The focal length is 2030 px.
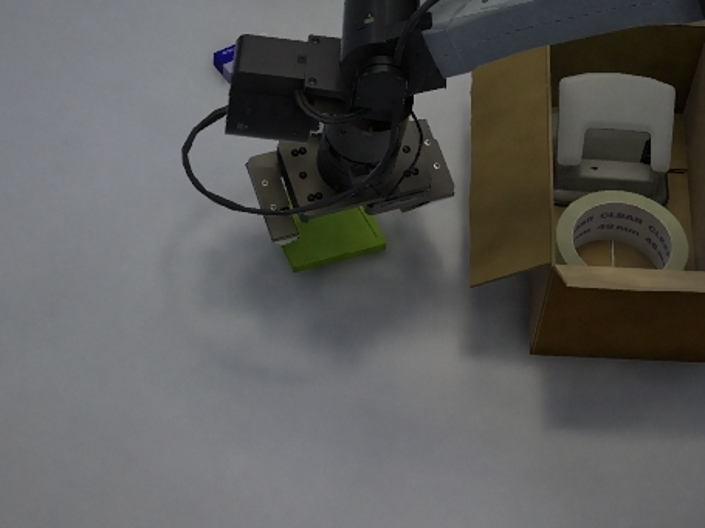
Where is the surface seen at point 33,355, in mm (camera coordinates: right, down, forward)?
(-236, 68, 1501)

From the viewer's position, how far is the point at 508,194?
4.951 ft

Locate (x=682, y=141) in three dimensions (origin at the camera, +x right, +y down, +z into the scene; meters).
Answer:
(0.272, -0.101, 1.675)

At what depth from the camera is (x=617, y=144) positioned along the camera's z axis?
5.443 feet

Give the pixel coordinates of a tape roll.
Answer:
[594,209]

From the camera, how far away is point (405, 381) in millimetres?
1512

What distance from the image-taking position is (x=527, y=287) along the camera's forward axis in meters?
1.58

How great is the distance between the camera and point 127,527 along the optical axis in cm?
141.8

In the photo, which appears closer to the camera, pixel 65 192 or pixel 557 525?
pixel 557 525

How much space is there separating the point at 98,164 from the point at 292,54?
11.46 inches

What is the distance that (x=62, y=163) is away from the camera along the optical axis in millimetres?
1617

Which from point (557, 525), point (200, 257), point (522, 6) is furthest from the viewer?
point (200, 257)

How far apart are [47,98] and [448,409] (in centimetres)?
43.2

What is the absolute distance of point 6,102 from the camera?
165.2 cm

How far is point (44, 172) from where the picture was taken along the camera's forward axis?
1.61 m

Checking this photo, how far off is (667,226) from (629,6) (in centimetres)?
30.2

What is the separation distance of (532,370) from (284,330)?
18.9cm
